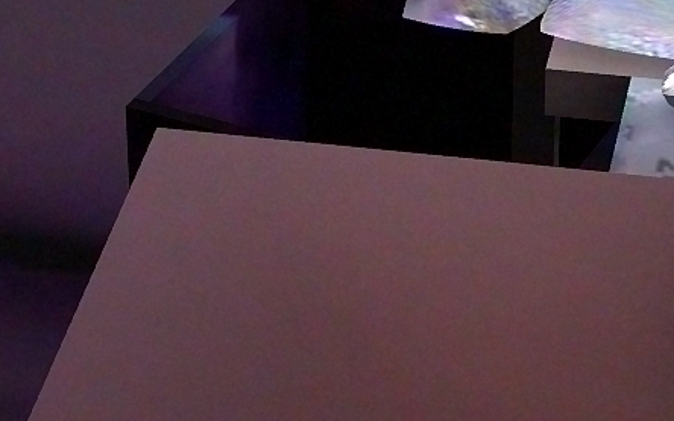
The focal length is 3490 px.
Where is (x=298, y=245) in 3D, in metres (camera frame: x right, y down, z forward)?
(-0.022, 0.020, 1.984)

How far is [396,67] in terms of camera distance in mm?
3406

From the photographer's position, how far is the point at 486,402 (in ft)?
6.105

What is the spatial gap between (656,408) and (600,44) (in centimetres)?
77.6

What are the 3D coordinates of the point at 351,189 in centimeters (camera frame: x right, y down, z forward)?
(0.8, -1.2, 203.2)

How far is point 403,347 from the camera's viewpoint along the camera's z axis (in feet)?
6.241

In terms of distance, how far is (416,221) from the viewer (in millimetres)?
2004

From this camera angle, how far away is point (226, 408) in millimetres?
1858

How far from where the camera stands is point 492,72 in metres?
3.355

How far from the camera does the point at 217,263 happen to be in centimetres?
197.0

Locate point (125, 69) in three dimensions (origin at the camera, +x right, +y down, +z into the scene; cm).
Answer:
(-24.6, -16.4, 405.3)

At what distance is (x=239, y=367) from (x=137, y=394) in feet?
0.193

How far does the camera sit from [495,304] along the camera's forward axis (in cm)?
193.5

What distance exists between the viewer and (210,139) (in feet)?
6.816
